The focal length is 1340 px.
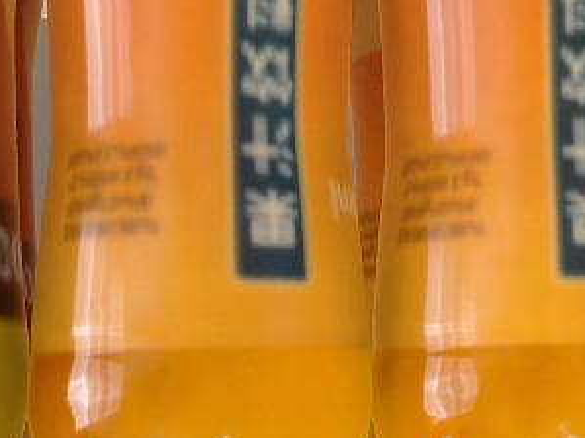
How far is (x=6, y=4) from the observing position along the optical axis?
26.1 cm

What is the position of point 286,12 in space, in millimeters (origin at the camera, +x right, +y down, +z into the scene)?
(-1, -37, 243)

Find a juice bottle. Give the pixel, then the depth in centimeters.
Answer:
(227, 38), 23.9 centimeters

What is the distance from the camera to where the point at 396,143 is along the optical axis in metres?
0.26

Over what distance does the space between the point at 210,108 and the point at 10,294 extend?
5.2cm

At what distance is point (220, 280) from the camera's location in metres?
0.23

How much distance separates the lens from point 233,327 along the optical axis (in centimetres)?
22.9

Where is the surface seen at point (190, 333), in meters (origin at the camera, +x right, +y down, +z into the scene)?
(-0.017, 0.019, 0.228)

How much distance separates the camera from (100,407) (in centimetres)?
23.0

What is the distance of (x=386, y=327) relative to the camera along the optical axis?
0.828 ft

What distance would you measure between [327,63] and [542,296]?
0.06m

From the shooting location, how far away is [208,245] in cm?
23.1

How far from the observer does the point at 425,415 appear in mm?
240
